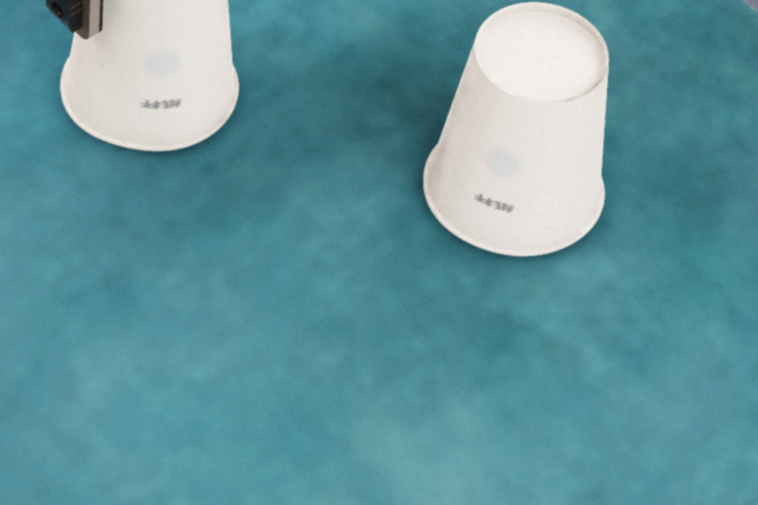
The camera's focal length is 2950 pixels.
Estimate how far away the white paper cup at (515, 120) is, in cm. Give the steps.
True span ≈ 10.2 cm
Edges: (511, 255), (519, 3)
Span in the image = √((519 − 511)² + (255 − 3)²) = 252 px
Distance = focal length × true span / span in the image = 2950 × 10.2 / 252 = 119.4 cm
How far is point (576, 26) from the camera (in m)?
1.150
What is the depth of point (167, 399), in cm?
111.8
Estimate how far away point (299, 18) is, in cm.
125.0
